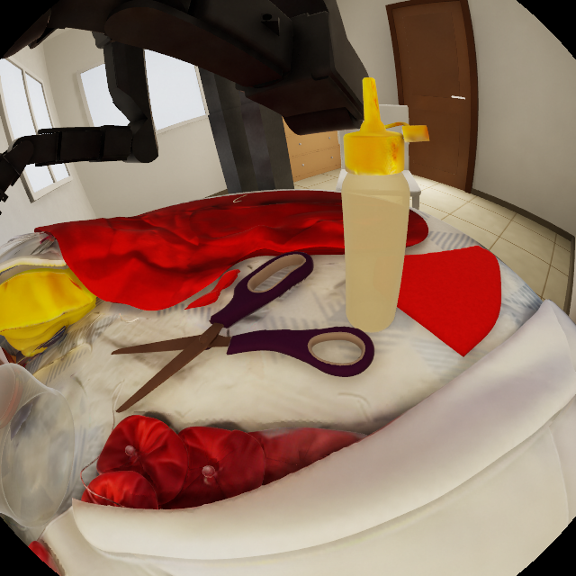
I want to know how far point (340, 286) is from the glue bottle @ (373, 250). Report lengths in inches.
3.3in

What is the distance between the camera and the purple handled scissors @ (301, 345)? Report lengths in inches.
5.9in

Of the two, the red fabric scrap @ (224, 279) and the glue bottle @ (373, 250), which one is farther back?
The red fabric scrap

